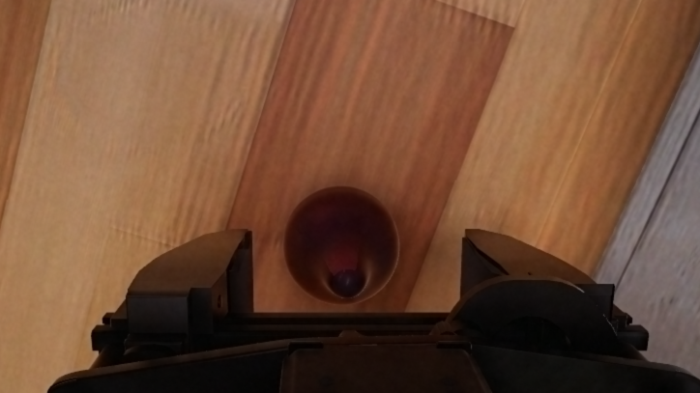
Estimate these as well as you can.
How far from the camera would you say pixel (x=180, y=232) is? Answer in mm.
Approx. 194 millimetres.
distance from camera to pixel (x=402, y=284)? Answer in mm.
Approx. 202 millimetres.
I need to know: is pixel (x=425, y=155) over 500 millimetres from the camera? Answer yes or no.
No.
